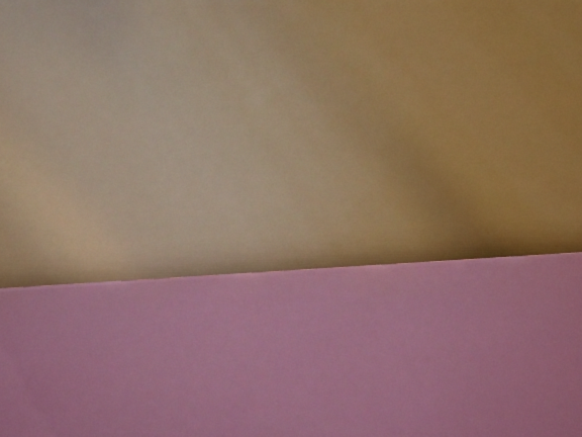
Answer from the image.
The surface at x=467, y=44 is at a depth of thirteen centimetres.
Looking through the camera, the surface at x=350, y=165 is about thirteen centimetres away.
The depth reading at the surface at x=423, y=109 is thirteen centimetres.
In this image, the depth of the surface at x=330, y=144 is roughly thirteen centimetres.
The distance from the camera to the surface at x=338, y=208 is thirteen centimetres.
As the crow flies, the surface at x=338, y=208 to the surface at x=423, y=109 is two centimetres.
